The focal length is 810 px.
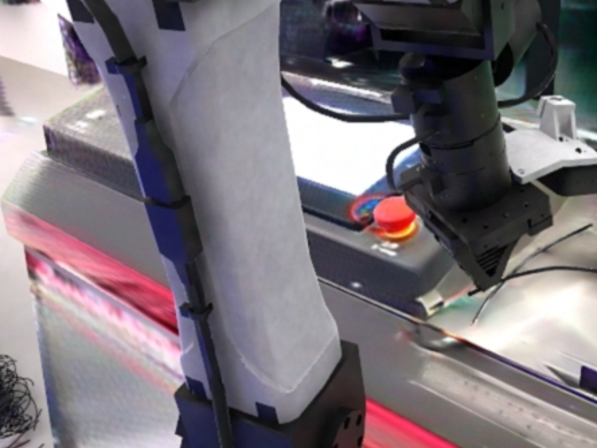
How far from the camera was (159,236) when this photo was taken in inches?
11.94

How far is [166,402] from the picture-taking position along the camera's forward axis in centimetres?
99.7

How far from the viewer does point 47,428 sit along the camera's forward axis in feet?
5.677

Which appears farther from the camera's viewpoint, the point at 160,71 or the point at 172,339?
the point at 172,339

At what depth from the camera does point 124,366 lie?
3.443 ft

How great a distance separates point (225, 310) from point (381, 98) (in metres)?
0.645

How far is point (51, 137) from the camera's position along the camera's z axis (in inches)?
43.05

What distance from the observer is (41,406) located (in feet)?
5.895

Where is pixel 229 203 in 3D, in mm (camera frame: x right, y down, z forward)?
(-26, -7, 299)

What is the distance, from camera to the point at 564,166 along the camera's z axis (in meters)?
0.552

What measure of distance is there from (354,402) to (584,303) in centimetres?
38.9

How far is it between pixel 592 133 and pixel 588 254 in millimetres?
147

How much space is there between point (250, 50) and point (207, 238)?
0.075 m

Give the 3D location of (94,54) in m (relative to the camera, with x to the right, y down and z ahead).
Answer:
(-0.071, -0.059, 0.283)

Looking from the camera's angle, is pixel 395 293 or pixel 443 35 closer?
pixel 443 35

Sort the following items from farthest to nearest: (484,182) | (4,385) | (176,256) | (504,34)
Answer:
(4,385), (484,182), (504,34), (176,256)

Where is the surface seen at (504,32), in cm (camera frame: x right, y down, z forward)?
(12.2, -11.3, 47.3)

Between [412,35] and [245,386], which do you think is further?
[412,35]

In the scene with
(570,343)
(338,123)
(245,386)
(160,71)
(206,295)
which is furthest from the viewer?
(338,123)

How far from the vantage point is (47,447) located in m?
1.677

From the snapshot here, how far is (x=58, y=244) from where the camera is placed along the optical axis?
1031mm

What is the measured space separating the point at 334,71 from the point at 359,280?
0.540 m

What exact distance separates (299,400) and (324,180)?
47.3cm
